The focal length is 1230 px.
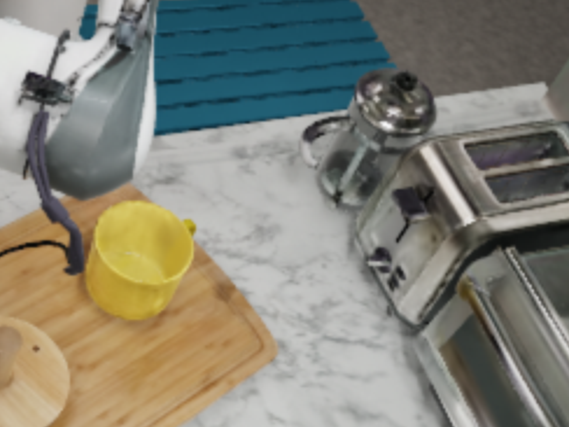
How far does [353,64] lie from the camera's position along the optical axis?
1.852 meters

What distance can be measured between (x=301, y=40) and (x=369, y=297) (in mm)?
508

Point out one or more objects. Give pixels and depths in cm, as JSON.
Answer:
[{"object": "yellow container", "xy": [136, 236], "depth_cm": 136.1}, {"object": "shiny domed lid", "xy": [385, 103], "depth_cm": 142.4}]

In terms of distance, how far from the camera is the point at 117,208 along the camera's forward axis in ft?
4.311

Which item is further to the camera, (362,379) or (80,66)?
(362,379)

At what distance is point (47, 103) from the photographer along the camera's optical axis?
29.16 inches

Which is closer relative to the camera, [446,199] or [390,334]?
[446,199]

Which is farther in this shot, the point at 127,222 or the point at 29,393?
the point at 127,222

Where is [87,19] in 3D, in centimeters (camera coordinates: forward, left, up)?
(171.4, 27.7, 27.2)

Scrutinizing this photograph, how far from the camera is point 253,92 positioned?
172.8cm

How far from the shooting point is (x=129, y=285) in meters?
1.264

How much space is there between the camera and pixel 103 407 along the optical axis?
1.246 meters

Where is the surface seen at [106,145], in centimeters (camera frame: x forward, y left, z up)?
(75.2, 11.0, 4.2)

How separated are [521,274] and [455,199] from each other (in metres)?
0.128

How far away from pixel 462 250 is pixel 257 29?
2.046ft

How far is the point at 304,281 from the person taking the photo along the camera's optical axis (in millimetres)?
1463

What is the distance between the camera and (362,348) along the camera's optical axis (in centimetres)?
142.7

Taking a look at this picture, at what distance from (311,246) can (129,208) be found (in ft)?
0.891
